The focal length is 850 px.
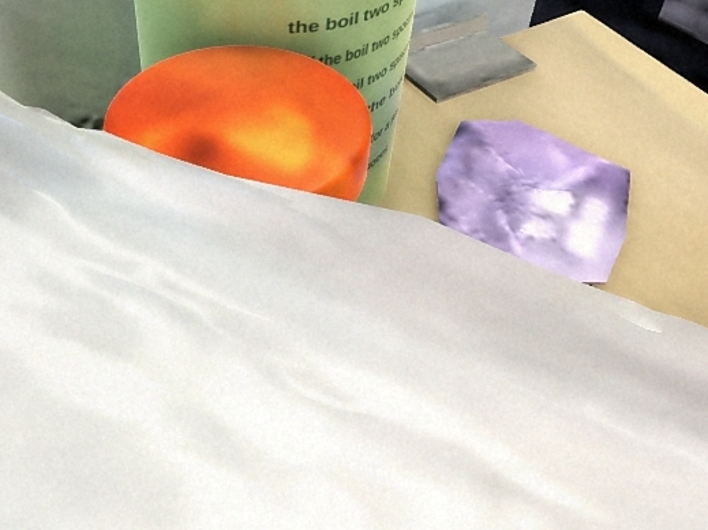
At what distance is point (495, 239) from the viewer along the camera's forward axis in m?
0.308

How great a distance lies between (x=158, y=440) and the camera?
11.0cm

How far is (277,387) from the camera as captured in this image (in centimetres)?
12.1

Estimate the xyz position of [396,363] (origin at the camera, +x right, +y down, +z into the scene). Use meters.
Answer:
(0.006, 0.015, 0.130)

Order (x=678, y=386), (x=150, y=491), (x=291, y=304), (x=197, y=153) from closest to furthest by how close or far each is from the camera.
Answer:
(x=150, y=491), (x=291, y=304), (x=678, y=386), (x=197, y=153)

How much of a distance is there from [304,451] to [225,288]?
28 millimetres

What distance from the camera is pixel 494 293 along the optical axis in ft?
0.535

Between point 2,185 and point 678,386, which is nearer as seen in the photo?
point 2,185

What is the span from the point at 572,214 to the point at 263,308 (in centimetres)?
21.4

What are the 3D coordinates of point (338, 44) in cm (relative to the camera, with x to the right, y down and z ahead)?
(-0.4, -6.3, 24.3)

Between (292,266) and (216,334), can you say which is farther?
(292,266)

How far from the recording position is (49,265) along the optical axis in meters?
0.121

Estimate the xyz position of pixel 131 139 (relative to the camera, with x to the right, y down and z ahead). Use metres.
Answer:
(-0.054, -0.031, 0.205)

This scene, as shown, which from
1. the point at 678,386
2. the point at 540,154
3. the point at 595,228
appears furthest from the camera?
the point at 540,154

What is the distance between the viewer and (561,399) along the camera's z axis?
0.144 meters

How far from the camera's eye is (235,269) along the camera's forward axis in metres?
0.134

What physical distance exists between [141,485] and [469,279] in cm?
8.0

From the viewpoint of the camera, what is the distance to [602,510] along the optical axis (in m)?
0.125

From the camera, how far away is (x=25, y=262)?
0.394ft

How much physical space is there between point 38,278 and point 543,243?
22.0 cm

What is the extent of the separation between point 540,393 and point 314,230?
0.163 feet

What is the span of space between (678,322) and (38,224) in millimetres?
119

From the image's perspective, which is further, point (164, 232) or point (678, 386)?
point (678, 386)
